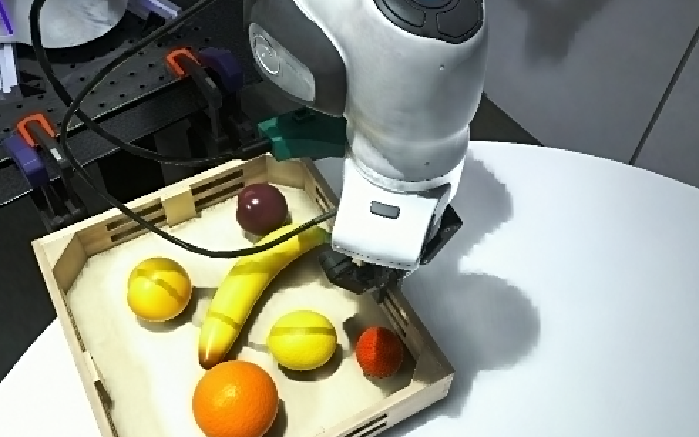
| the dark red fruit @ (269, 205) depth from viewpoint | 29.8 inches |
| the small red fruit @ (373, 359) camera range | 26.7 inches |
| the yellow lemon @ (292, 349) → the small red fruit @ (373, 359) length | 2.8 inches |
| distance camera to the yellow lemon @ (292, 349) | 26.5 inches |
| the large orange fruit @ (248, 410) or pixel (585, 54) farther away | Pixel (585, 54) |
| more distant: pixel (444, 41) or pixel (675, 397) | Pixel (675, 397) |
